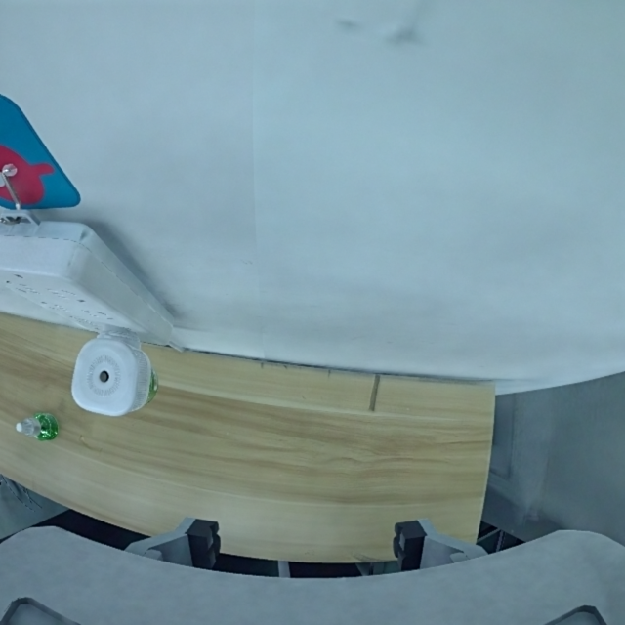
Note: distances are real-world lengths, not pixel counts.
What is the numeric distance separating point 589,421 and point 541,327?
0.52 metres

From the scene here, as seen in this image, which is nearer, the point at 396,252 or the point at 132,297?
the point at 396,252

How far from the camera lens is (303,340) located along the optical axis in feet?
1.08

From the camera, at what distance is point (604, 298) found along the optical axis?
154mm

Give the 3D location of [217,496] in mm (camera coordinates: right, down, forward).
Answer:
(-137, 266, 398)

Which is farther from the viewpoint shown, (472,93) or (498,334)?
(498,334)

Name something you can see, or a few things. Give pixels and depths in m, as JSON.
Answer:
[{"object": "white power strip", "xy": [35, 246], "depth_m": 0.109}, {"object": "green liquid bottle", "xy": [49, 426], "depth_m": 0.359}, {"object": "white mosquito repellent heater", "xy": [121, 367], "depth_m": 0.196}]

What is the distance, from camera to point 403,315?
229 mm

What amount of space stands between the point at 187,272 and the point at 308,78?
150mm

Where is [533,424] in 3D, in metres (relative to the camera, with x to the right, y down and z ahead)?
(0.582, 0.294, 0.671)

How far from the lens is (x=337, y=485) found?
424 millimetres

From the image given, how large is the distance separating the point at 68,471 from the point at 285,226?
532mm

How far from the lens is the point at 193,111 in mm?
76

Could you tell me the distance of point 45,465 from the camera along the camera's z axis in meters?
0.36

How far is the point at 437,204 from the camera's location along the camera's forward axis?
0.11 meters

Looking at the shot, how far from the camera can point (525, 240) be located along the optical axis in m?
0.12

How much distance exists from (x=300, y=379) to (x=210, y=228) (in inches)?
13.90

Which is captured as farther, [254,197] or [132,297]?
[132,297]
